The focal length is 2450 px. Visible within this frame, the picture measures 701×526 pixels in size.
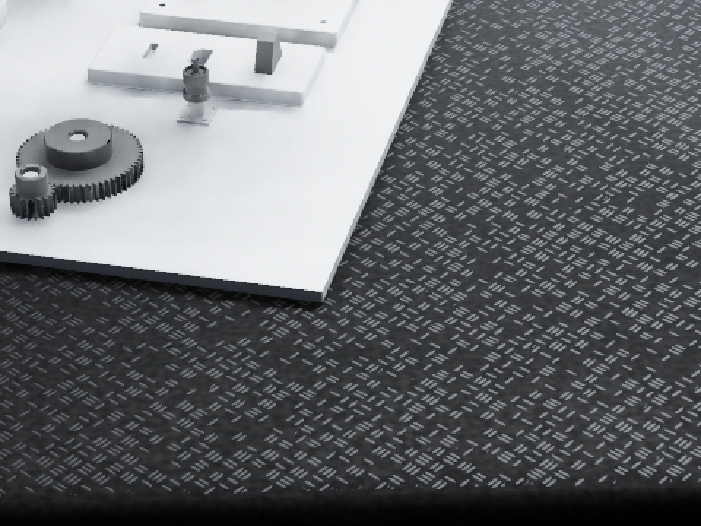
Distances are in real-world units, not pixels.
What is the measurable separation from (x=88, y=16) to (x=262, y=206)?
22.0 cm

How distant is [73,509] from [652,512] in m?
0.238

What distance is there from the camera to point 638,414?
105.2 cm

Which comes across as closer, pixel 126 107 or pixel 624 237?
pixel 624 237

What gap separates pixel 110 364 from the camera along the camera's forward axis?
1.088m

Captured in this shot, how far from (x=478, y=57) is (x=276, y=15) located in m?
0.112

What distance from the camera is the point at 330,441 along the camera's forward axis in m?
1.039

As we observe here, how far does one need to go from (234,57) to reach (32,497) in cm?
35.2

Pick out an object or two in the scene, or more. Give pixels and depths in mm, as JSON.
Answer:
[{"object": "grey round disc", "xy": [113, 148], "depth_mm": 1210}, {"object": "small grey gear", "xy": [38, 187], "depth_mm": 1169}, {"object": "small grey block", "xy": [270, 60], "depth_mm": 1269}, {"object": "grey stepped cylinder", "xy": [202, 94], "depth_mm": 1242}]

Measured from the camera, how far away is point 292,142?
123.2 centimetres

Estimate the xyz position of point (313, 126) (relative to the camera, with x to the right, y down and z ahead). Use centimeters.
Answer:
(-1.9, -6.9, 124.5)

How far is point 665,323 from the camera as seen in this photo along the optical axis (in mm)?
1108

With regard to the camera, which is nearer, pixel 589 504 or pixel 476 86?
pixel 589 504

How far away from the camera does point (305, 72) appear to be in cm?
127.3

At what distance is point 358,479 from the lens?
1.017m

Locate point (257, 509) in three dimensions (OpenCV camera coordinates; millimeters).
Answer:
(-38, 101, 1005)

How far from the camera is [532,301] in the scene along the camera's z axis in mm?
1125

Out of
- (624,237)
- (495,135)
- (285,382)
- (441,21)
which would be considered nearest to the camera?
(285,382)
